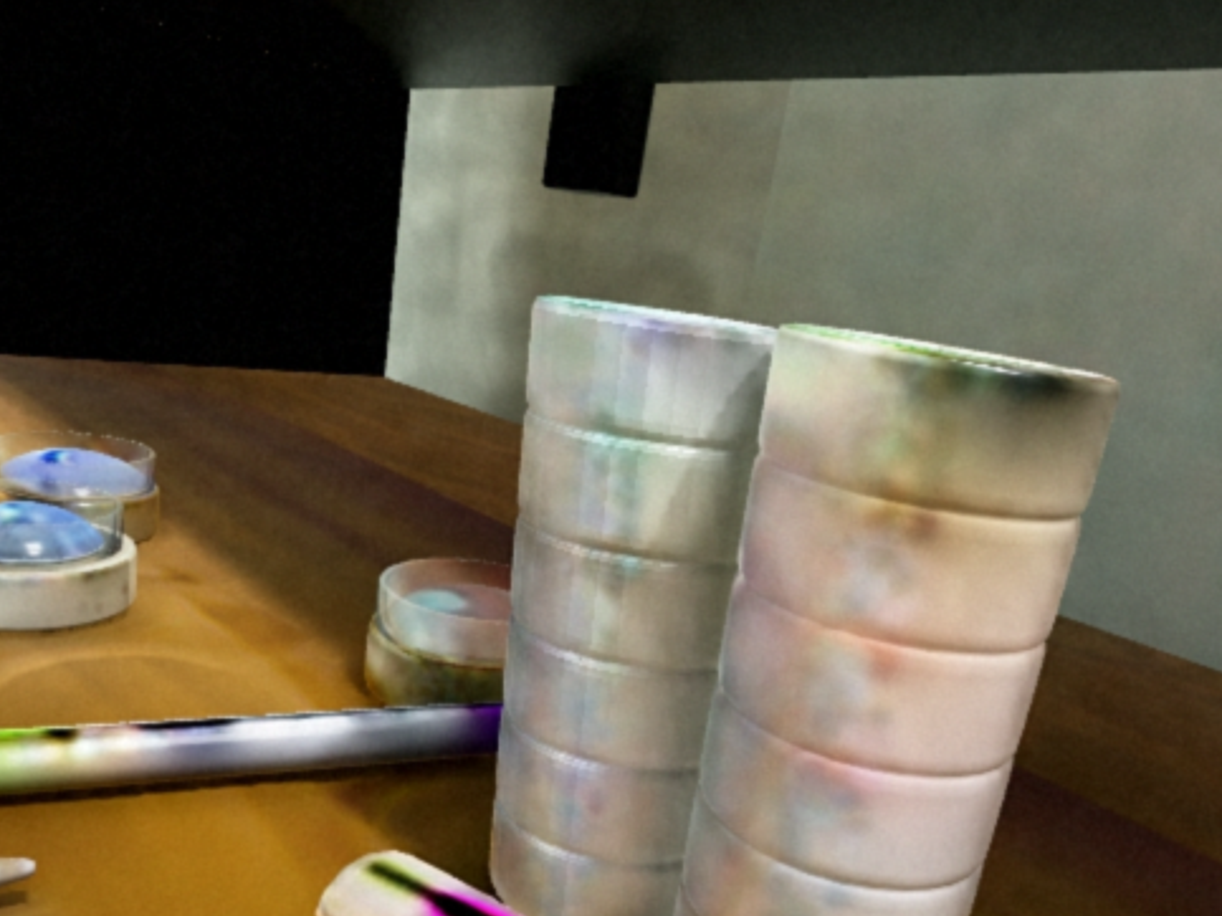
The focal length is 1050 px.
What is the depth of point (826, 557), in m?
0.092
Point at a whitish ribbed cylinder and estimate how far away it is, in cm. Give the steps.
Location: (869, 810)
Edge pixels: (713, 687), (1019, 741)
Span in the image = sqrt((1019 - 713)^2 + (741 - 687)^2) = 311 px
True span ≈ 2.9 cm
Depth = focal length * true span / span in the image = 1050 * 2.9 / 311 = 9.8 cm
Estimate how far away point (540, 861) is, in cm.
12.3
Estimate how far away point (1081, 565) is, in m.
0.344
